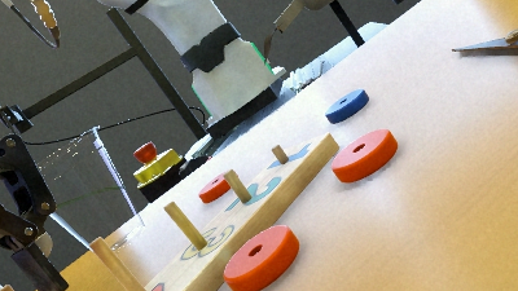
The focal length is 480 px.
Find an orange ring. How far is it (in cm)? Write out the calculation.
Location: (385, 145)
Opposite edges: (335, 175), (393, 137)
Apparent span = sqrt((393 - 335)^2 + (175 - 137)^2) = 69 px
True span: about 3.6 cm
Depth = focal length * true span / apparent span = 480 * 3.6 / 69 = 25.0 cm
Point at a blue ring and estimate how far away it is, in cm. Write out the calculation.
Location: (359, 97)
Opposite edges: (327, 119), (366, 93)
Apparent span = sqrt((366 - 327)^2 + (119 - 93)^2) = 47 px
True span: about 3.6 cm
Depth = focal length * true span / apparent span = 480 * 3.6 / 47 = 36.8 cm
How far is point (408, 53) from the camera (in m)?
0.445
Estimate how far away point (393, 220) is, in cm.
18.9
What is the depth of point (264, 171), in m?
0.329
